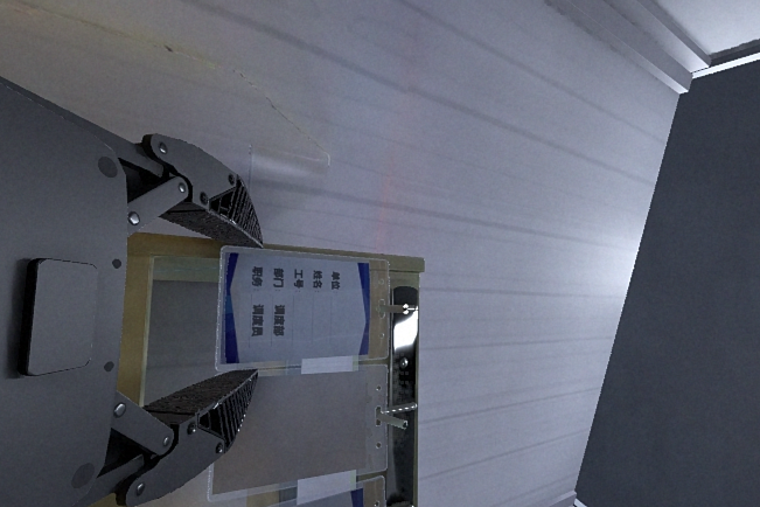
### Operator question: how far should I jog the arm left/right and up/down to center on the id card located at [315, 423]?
3.5 centimetres right, 7.8 centimetres down

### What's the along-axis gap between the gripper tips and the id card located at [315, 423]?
1.3 centimetres

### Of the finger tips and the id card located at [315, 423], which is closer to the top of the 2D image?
the finger tips

